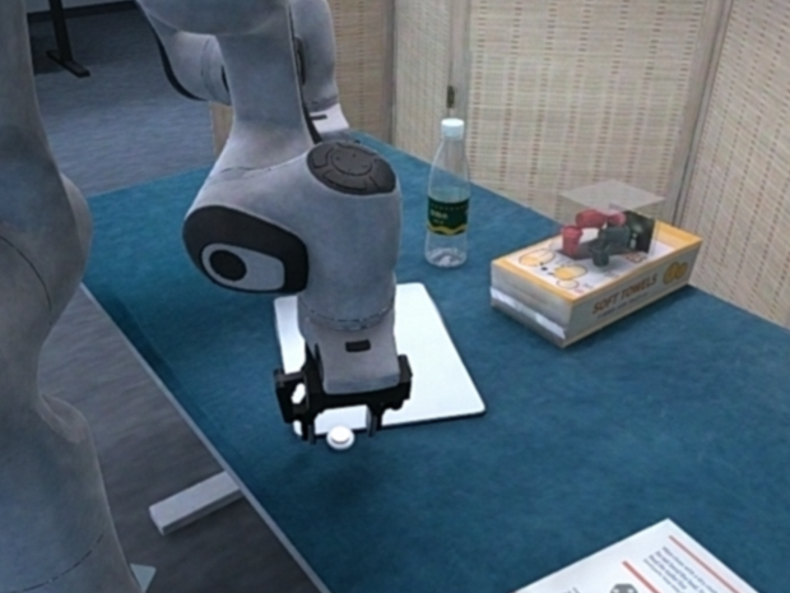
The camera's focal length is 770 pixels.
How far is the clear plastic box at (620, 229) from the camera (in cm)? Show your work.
Real size: about 14.0 cm
Endpoints: (554, 214), (657, 238)
Size in pixels = sqrt((657 - 554)^2 + (238 - 214)^2) = 106 px
Depth = focal length * real size / size in pixels = 770 * 14.0 / 106 = 101.7 cm
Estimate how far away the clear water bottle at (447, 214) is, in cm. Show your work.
Real size: about 19.5 cm
Endpoints: (445, 266), (451, 137)
Size in pixels = sqrt((451 - 445)^2 + (266 - 137)^2) = 129 px
Depth = focal length * real size / size in pixels = 770 * 19.5 / 129 = 116.4 cm
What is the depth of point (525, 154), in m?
1.672
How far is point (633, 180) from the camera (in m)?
1.647
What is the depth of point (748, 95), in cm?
134.4
